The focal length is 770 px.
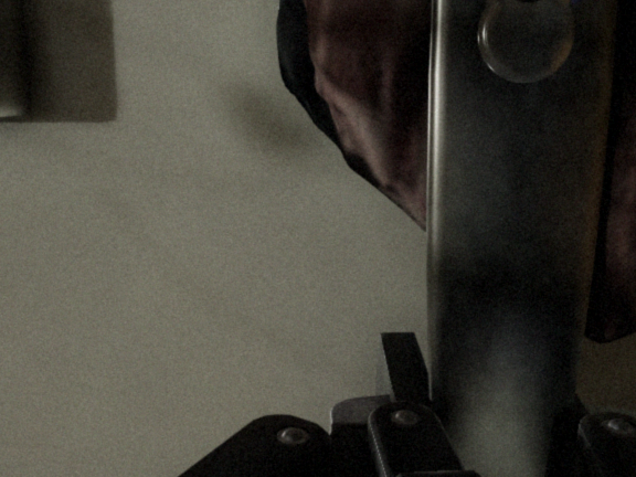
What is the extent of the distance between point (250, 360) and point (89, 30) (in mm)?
93

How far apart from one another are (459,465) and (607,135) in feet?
0.18

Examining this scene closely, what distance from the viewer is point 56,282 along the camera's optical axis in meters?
0.20

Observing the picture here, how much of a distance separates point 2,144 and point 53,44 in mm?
30

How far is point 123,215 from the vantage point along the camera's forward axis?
0.20 m

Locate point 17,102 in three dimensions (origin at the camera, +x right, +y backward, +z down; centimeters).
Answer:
(-7.4, -18.9, -3.4)

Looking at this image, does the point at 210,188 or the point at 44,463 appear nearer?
the point at 210,188

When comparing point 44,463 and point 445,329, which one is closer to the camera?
point 445,329

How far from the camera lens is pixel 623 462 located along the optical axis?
113 mm

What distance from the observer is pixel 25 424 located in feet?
0.71

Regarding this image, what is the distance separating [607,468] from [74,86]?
0.15 metres

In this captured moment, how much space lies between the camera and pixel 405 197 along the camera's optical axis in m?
0.14

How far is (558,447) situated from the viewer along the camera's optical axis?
0.436 feet

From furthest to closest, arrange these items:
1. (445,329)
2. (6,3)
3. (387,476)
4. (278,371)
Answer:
(278,371) > (6,3) > (445,329) > (387,476)

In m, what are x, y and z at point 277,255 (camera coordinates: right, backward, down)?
(-0.010, -0.196, 0.004)

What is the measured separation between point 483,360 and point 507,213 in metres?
0.03

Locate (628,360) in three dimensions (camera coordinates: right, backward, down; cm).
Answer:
(7.7, -19.1, 3.0)

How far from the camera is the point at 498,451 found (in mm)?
136

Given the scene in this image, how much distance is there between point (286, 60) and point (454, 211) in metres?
0.05

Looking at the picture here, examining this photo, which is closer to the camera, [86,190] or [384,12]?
[384,12]

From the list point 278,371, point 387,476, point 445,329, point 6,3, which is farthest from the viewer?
point 278,371

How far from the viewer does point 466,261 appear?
0.412ft

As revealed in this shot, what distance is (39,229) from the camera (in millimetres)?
202
